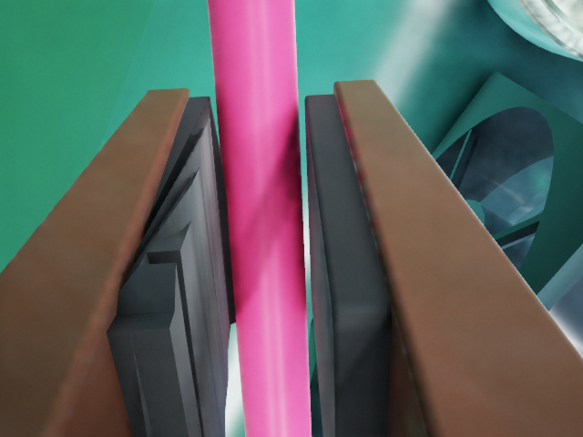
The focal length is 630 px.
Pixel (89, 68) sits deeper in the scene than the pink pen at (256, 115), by seventeen centimetres.
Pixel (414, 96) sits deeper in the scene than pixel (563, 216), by ten centimetres.
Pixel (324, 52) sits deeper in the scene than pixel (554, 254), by ten centimetres.
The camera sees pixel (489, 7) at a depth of twenty-one centimetres.
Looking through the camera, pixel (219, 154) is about six centimetres away.
